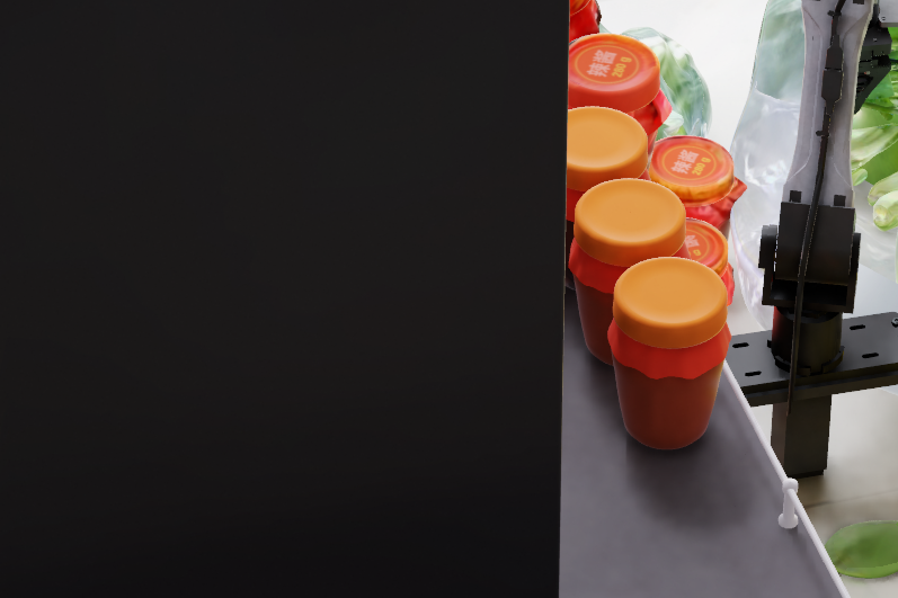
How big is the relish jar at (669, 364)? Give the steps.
Real span ~ 14.9 cm
Edges: (669, 257), (669, 449)
Span in the image = 449 - 257 = 192 px
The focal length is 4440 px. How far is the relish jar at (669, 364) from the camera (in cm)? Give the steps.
Depth = focal length * real span / span in the image = 4440 * 14.9 / 192 = 344.6 cm
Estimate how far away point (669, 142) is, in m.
4.245
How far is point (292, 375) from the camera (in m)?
2.939
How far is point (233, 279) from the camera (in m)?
2.872
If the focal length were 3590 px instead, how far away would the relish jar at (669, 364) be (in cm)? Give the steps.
Depth = focal length * real span / span in the image = 3590 * 14.9 / 192 = 278.6 cm
